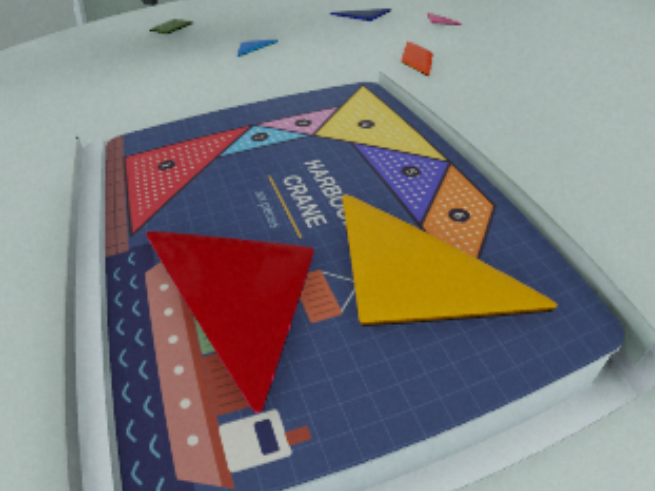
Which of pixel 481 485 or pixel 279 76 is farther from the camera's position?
pixel 279 76

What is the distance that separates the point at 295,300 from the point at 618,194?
0.179 metres

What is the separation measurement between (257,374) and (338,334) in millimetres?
25

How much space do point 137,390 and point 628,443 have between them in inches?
5.84

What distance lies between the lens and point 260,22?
1.345 feet

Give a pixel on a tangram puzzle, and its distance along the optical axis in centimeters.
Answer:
(180,422), 11.3 centimeters

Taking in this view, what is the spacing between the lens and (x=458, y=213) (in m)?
0.172

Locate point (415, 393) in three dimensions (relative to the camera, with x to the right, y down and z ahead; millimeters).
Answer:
(22, 36, 119)

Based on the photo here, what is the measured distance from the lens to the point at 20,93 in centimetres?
34.2

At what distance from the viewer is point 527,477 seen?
125 mm

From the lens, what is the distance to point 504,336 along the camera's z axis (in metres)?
0.131

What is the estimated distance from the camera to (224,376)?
124 mm

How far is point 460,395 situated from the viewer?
0.118 m

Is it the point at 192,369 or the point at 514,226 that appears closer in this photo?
the point at 192,369

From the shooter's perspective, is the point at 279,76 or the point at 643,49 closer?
the point at 279,76

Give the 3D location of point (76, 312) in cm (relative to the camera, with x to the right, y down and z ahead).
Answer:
(-7.9, 2.1, 14.3)

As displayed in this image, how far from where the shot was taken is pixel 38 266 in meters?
0.192

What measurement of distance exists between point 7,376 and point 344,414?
12.5 centimetres
